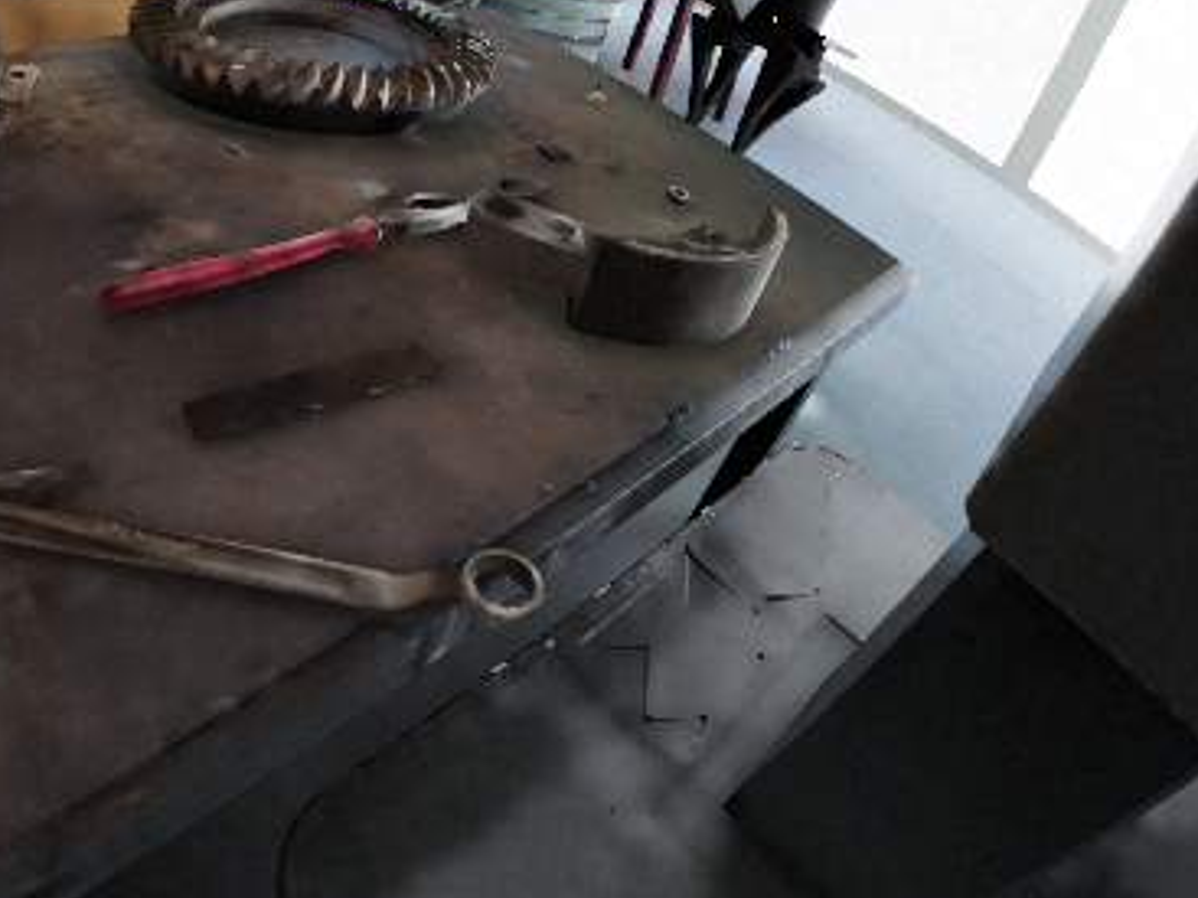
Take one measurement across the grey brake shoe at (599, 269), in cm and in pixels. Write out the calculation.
Real span ~ 15.4 cm
Edge pixels: (479, 262), (766, 279)
Span in the image = sqrt((766 - 479)**2 + (279 - 262)**2) = 288 px
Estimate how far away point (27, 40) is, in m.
0.680
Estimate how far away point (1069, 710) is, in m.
0.240
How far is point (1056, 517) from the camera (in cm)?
20.8
